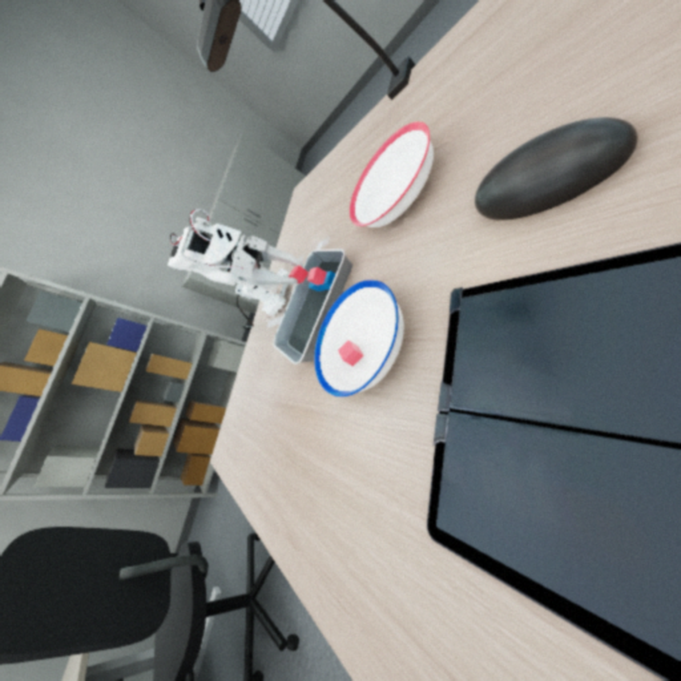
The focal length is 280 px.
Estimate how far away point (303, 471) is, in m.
0.374
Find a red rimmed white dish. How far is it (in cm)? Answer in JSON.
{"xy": [375, 206], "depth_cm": 42.3}
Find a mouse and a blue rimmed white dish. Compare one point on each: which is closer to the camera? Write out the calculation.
Mouse: at (512, 190), depth: about 22.5 cm
Blue rimmed white dish: at (354, 311), depth: about 37.1 cm
Compare the depths: 22.5 < 37.1
Answer: mouse
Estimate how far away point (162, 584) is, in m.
1.133
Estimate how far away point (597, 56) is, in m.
0.232
